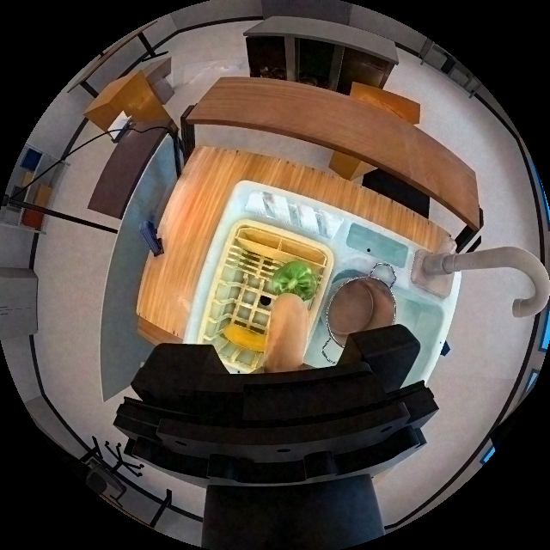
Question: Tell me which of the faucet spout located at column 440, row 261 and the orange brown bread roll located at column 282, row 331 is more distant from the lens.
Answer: the faucet spout

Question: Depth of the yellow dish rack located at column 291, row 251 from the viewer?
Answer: roughly 25.6 cm

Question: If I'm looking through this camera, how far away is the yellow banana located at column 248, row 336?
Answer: roughly 25.3 cm

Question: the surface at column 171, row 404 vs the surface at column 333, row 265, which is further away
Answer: the surface at column 333, row 265

